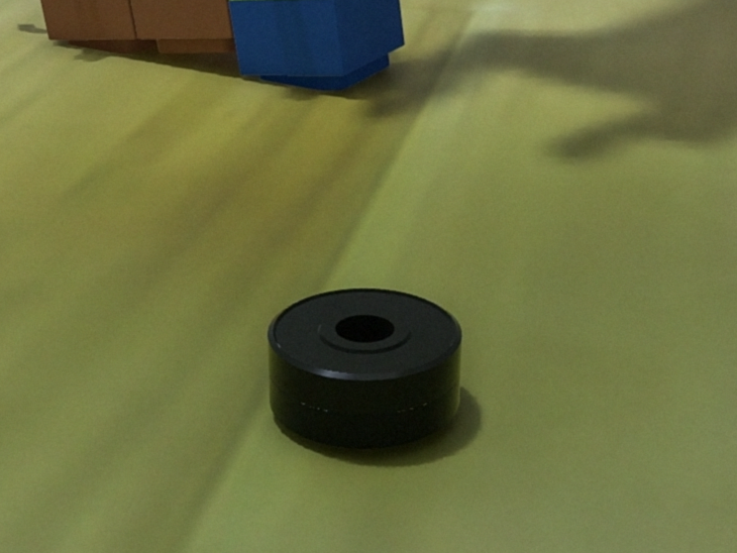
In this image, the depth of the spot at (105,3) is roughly 343 millimeters.
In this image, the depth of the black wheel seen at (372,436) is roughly 177 millimeters.
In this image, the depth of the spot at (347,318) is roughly 188 millimeters.
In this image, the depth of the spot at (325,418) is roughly 177 millimeters.
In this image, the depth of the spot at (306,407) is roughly 177 millimeters.
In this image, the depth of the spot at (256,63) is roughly 326 millimeters.
